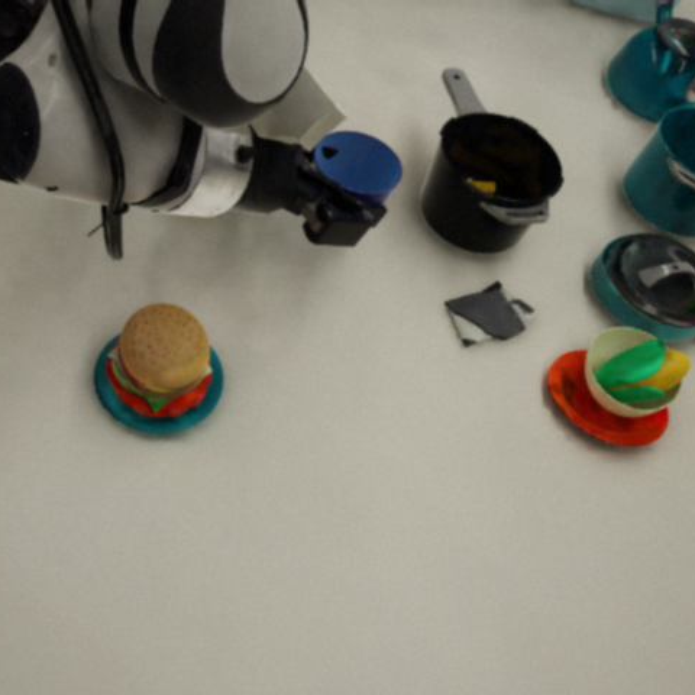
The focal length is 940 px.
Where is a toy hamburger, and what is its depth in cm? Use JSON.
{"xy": [167, 340], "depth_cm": 67.2}
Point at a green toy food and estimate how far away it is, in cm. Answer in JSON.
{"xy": [652, 364], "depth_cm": 76.0}
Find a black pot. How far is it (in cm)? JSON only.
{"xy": [465, 149], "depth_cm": 90.9}
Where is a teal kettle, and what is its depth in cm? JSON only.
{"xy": [662, 80], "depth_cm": 101.9}
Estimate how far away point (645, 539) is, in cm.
73.4
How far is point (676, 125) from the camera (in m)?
0.958
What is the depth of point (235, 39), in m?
0.514
